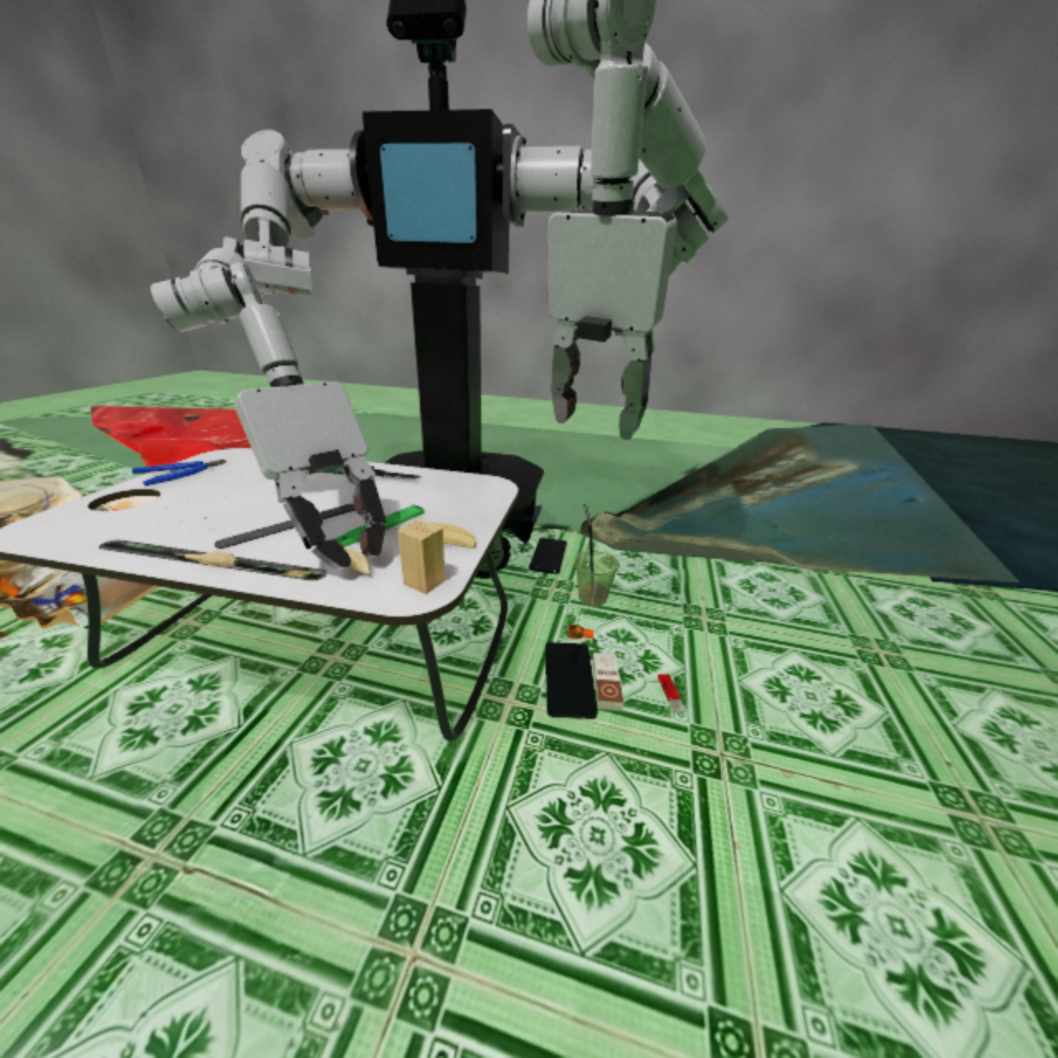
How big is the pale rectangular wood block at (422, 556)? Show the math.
Actual size ≈ 11.3 cm
Endpoints: (418, 519), (426, 593)
Size in pixels = sqrt((426 - 418)^2 + (593 - 519)^2) = 74 px
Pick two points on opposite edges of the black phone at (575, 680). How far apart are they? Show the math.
Actual size ≈ 10.8 cm
Endpoints: (545, 680), (593, 680)
Size in pixels = 593 - 545 = 48 px
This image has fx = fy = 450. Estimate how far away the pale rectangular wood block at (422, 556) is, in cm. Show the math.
Distance = focal length * actual size / size in pixels = 450 * 11.3 / 74 = 68.7 cm
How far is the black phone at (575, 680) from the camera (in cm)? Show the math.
Distance = focal length * actual size / size in pixels = 450 * 10.8 / 48 = 101.2 cm
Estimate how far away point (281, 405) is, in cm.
66.0
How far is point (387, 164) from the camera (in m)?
0.966
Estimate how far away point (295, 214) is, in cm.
110.4
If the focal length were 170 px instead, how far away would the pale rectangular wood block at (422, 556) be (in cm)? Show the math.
Distance = focal length * actual size / size in pixels = 170 * 11.3 / 74 = 26.0 cm
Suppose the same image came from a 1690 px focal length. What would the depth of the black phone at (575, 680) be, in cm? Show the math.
Distance = focal length * actual size / size in pixels = 1690 * 10.8 / 48 = 380.2 cm
